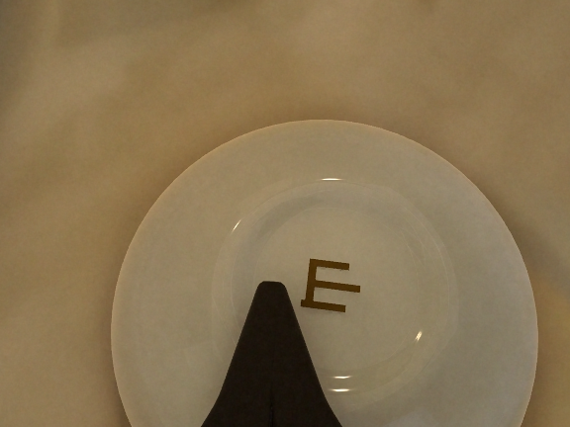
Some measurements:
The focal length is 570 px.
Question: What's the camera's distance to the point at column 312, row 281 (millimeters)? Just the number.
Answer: 126

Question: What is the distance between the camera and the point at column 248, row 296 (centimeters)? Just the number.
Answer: 12

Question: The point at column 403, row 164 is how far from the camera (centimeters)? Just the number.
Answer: 14

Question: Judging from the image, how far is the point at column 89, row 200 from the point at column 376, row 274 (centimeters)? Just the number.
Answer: 10

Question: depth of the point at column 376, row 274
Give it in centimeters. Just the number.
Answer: 13

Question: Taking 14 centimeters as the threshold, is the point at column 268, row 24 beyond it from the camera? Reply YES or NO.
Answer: YES

